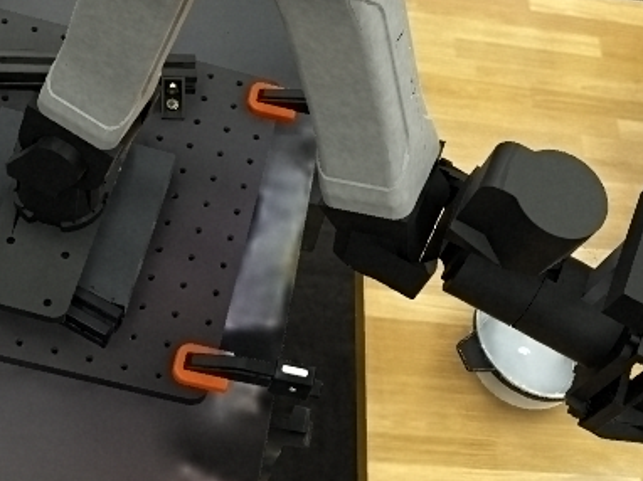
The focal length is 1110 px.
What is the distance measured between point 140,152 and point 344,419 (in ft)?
2.976

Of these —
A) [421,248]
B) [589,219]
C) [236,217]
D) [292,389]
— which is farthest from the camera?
[236,217]

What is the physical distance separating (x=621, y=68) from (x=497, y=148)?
2.099 ft

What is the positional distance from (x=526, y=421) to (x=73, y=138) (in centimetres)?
47.9

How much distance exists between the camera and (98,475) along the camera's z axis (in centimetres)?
78.1

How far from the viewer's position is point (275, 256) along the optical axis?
894 millimetres

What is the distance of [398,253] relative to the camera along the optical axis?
2.154 ft

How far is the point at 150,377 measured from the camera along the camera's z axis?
2.656 ft

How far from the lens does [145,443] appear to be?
0.798 m

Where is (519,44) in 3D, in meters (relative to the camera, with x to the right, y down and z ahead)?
(0.213, -0.212, 1.185)

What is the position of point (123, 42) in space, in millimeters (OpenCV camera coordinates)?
(-110, -110, 620)

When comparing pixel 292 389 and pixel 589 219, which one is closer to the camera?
pixel 589 219

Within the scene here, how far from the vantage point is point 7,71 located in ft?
2.920

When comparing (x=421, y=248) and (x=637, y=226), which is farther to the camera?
(x=421, y=248)

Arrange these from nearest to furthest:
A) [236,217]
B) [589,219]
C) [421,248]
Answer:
1. [589,219]
2. [421,248]
3. [236,217]

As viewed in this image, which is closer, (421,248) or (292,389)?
(421,248)

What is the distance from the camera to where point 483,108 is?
44.52 inches

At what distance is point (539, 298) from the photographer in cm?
65.5

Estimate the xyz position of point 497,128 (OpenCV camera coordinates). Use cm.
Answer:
(17.9, -11.4, 112.1)

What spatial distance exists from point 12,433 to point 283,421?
0.671ft

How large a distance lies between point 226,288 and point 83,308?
0.111 meters

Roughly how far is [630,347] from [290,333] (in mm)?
1144

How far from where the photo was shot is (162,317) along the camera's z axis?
83.5 centimetres
